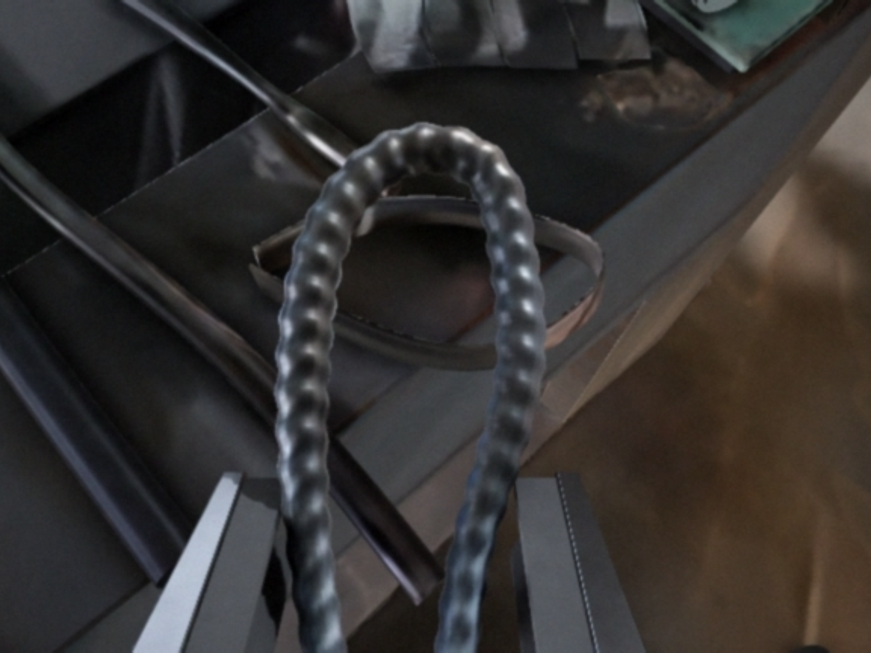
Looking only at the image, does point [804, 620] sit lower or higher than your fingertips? Point [804, 620] is lower in the image.
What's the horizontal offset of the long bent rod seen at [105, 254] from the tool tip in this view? About 138 mm left, I think.
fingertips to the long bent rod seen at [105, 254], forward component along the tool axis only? The long bent rod seen at [105, 254]: 209 mm.
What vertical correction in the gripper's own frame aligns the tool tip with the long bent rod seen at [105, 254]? It's 27 mm down in the gripper's frame.
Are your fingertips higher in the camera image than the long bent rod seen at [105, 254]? No.
